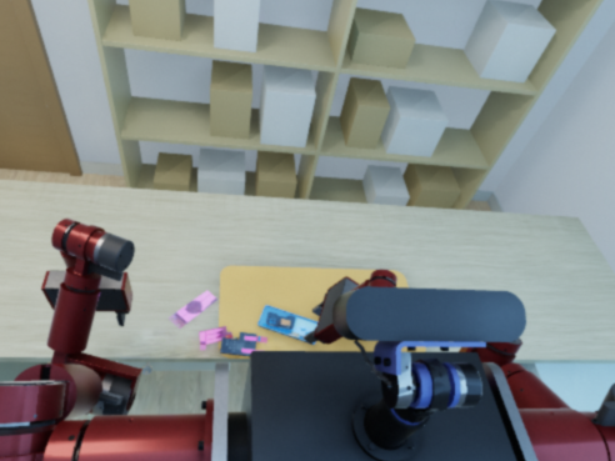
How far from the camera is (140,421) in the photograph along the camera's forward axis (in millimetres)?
454

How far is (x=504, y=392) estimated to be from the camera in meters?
0.507

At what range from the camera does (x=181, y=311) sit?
43.27 inches

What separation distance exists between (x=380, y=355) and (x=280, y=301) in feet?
2.767

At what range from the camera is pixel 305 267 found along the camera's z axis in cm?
128.0

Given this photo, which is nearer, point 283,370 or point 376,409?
point 376,409

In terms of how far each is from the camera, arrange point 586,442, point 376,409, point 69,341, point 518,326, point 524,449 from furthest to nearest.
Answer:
point 69,341
point 586,442
point 524,449
point 376,409
point 518,326

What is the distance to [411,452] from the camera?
412 millimetres

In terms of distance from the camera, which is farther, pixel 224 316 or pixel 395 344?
pixel 224 316

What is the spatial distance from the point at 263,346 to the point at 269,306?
4.78 inches

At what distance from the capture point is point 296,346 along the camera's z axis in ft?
3.579

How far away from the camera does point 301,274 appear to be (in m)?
1.261

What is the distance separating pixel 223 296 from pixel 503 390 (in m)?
0.804

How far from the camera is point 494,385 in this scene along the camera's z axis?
0.518 meters

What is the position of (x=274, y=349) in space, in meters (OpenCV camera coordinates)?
(-0.088, 0.320, 1.074)

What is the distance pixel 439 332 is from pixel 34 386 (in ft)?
1.391

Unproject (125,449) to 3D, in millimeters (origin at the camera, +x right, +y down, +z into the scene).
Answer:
(-195, 237, 420)
